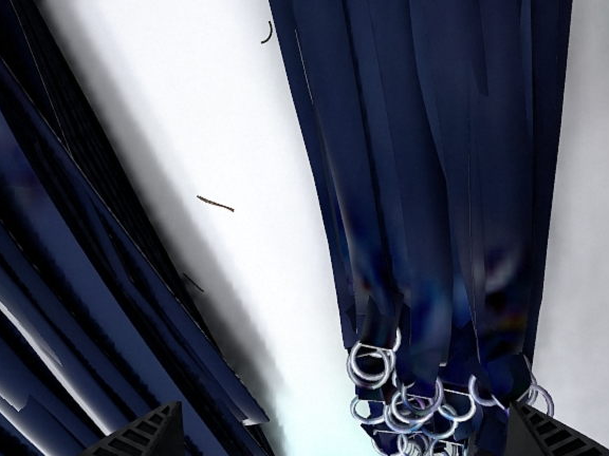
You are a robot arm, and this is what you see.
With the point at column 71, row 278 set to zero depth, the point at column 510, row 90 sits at -39 mm.
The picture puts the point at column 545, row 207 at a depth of 194 mm.
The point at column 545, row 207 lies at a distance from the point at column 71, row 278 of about 198 mm.
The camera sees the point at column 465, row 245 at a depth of 196 mm.
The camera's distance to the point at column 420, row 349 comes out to 227 mm.
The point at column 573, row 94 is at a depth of 220 mm.
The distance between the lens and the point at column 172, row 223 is 259 mm.
